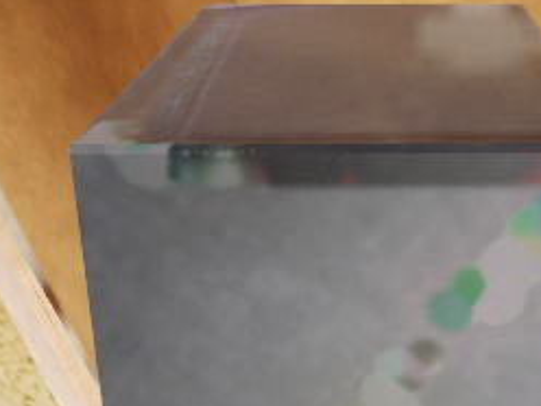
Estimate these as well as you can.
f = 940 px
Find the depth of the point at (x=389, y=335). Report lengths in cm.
12.8
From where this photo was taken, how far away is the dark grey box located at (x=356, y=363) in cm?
13.0
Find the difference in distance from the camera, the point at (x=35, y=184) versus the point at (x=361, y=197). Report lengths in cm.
24.2
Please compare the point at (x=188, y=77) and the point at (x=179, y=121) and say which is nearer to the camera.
point at (x=179, y=121)
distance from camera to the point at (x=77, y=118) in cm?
39.5
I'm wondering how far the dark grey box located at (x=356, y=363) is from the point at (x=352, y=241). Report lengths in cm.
1.9
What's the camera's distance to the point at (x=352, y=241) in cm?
12.3
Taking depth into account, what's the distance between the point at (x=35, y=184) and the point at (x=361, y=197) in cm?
26.1
